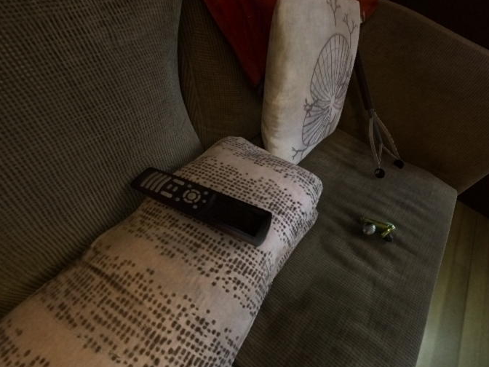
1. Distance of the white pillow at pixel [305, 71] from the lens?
493 mm
